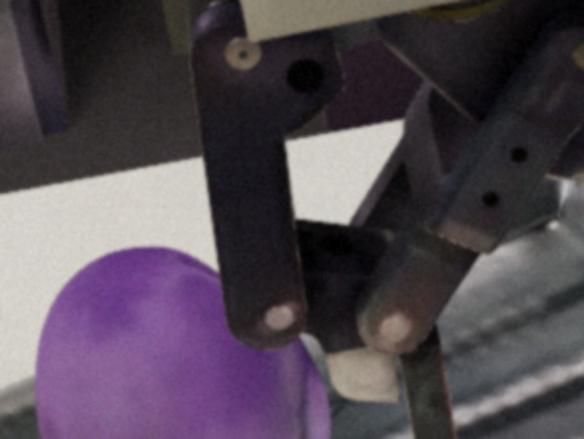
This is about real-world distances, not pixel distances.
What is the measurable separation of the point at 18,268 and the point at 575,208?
0.570ft

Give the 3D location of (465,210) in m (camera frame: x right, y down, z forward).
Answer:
(0.027, -0.001, 0.437)

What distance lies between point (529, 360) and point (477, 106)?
336mm

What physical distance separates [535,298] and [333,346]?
1.086 feet

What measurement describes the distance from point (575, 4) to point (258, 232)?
0.06m

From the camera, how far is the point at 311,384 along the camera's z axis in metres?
0.70

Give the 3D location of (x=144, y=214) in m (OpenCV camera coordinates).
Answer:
(-0.046, -0.002, 0.885)

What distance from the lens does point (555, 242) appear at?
2.660ft

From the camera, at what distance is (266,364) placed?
68.8 centimetres

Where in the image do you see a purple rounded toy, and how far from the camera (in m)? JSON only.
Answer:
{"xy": [132, 408], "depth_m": 0.680}

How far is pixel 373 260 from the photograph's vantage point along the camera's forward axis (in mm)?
458

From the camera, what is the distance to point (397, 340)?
45.3 cm

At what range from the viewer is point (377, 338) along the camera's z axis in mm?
453

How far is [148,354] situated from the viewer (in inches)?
26.86

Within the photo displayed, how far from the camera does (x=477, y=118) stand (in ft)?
1.44
